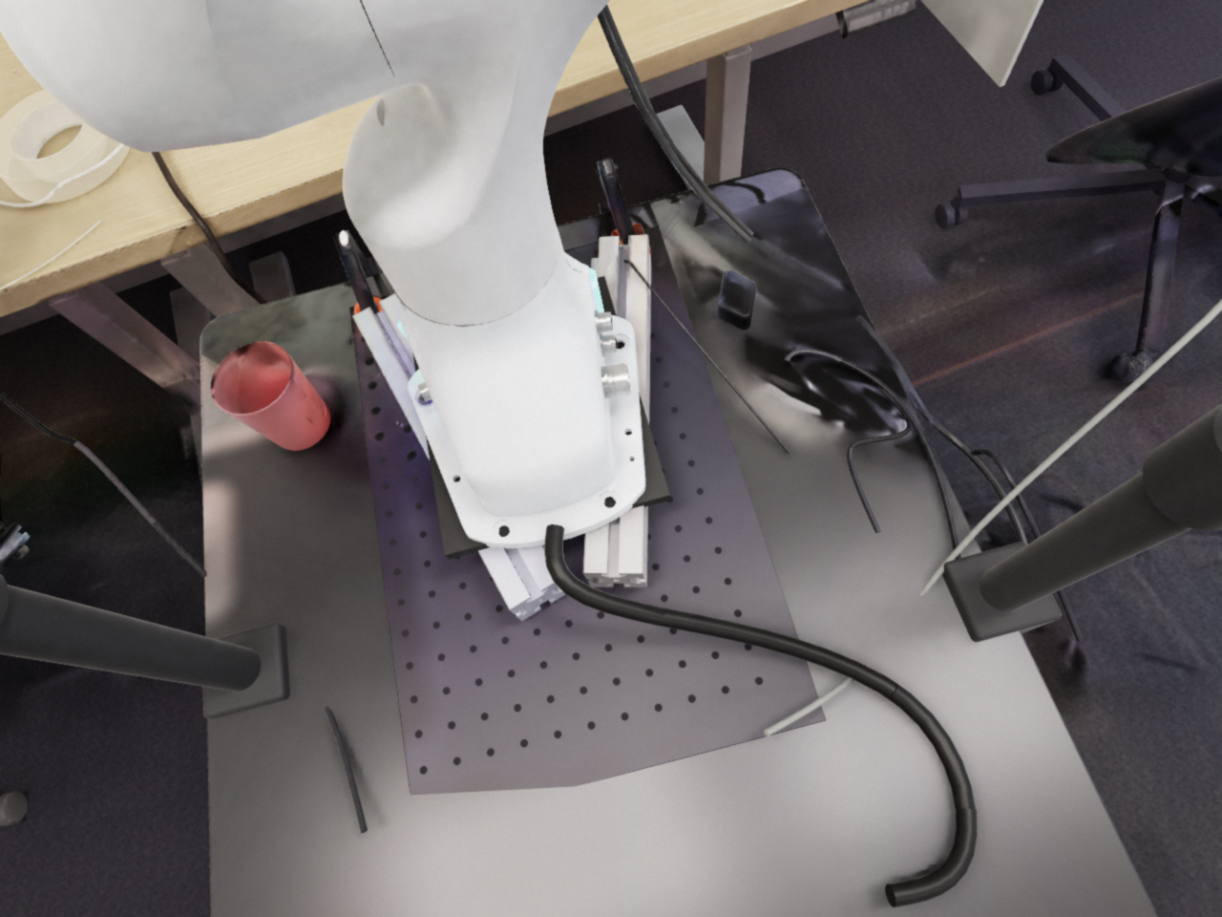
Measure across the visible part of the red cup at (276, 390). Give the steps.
Physical size ≈ 6.7 cm
Endpoints: (253, 429), (294, 362)
Apparent size = √((294 − 253)² + (429 − 362)²) = 79 px
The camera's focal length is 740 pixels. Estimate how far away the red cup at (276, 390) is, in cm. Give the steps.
Distance from the camera = focal length × physical size ÷ apparent size = 740 × 6.7 ÷ 79 = 62.8 cm
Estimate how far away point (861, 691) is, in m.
0.532
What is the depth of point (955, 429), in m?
1.431
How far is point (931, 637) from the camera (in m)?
0.542
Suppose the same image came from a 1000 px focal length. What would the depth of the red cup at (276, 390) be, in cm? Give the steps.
Distance from the camera = focal length × physical size ÷ apparent size = 1000 × 6.7 ÷ 79 = 84.8 cm
